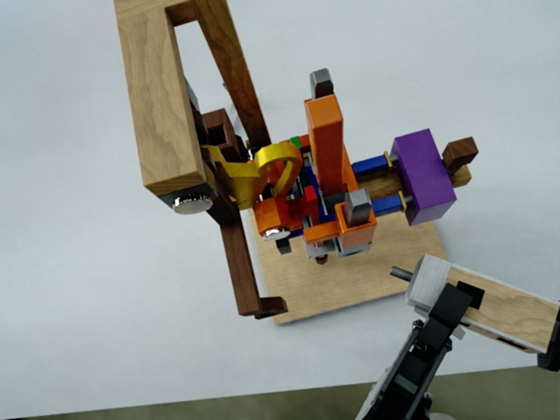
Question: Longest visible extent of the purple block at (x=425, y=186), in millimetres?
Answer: I'd say 65 mm.

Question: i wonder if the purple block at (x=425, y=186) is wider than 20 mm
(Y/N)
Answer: Y

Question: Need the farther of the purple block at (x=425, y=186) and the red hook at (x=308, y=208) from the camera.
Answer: The purple block is the more distant one.

